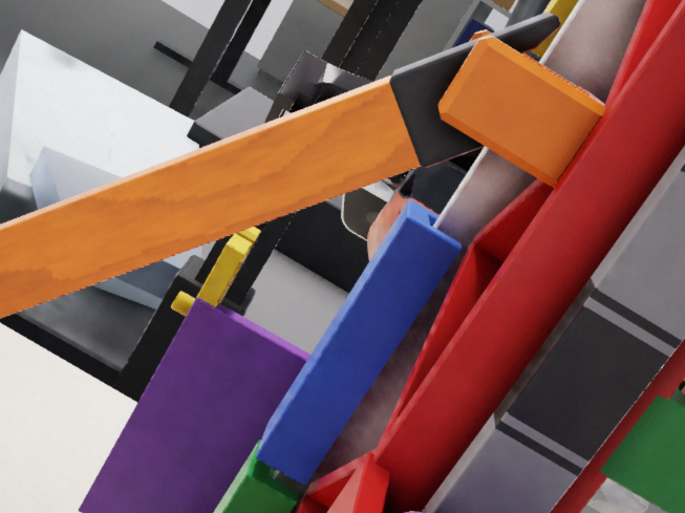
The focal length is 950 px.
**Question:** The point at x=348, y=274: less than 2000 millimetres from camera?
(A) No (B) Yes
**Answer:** (B)

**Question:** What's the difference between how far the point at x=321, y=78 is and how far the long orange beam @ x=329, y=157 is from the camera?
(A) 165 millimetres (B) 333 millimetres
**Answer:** (A)

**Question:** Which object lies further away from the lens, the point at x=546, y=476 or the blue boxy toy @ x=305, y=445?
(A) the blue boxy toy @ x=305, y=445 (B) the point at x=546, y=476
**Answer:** (A)

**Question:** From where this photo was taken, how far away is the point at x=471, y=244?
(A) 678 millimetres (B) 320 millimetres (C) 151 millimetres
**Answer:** (C)

